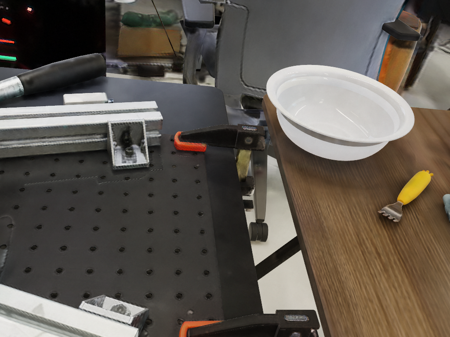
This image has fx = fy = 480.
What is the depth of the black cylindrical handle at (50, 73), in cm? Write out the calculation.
Actual span ≈ 3.3 cm
Opposite edges: (48, 64), (54, 89)
Span in the image = √((54 − 48)² + (89 − 64)²) = 26 px
Distance from the camera = focal length × actual span / span in the image = 480 × 3.3 / 26 = 60.9 cm
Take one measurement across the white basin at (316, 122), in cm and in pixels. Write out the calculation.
Actual span ≈ 19.1 cm
Opposite edges: (268, 97), (408, 132)
Span in the image = √((408 − 268)² + (132 − 97)²) = 144 px
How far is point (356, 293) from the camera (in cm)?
50.2
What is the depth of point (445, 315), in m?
0.496
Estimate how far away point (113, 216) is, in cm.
47.3
